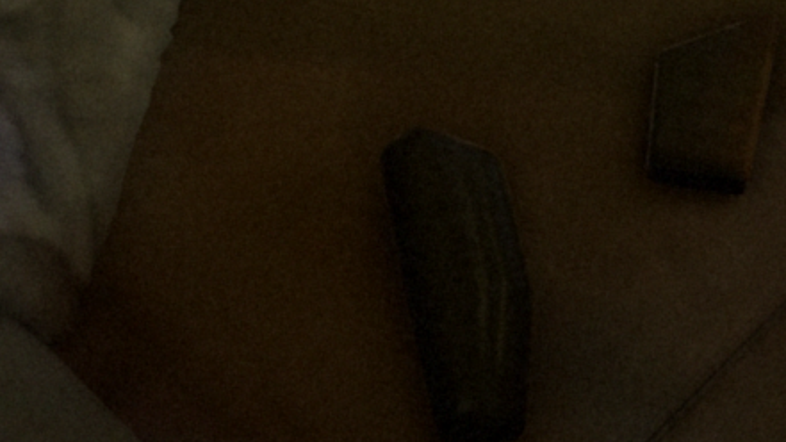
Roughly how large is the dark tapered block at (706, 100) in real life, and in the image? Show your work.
True span ≈ 7.8 cm
Edges: (689, 187), (721, 30)
Apparent span = √((721 - 689)² + (187 - 30)²) = 160 px
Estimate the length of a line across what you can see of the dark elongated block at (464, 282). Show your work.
True span ≈ 5.4 cm
Edges: (403, 295), (529, 270)
Apparent span = √((529 - 403)² + (295 - 270)²) = 128 px
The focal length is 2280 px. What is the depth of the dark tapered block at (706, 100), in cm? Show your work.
Depth = focal length × true span / apparent span = 2280 × 7.8 / 160 = 111.2 cm
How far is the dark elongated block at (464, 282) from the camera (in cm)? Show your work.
Depth = focal length × true span / apparent span = 2280 × 5.4 / 128 = 96.2 cm
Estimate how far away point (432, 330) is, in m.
0.95
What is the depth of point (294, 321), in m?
0.99
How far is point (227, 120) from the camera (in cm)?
103.5
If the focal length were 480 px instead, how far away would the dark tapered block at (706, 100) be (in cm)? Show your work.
Depth = focal length × true span / apparent span = 480 × 7.8 / 160 = 23.4 cm
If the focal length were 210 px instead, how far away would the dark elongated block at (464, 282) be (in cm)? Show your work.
Depth = focal length × true span / apparent span = 210 × 5.4 / 128 = 8.9 cm
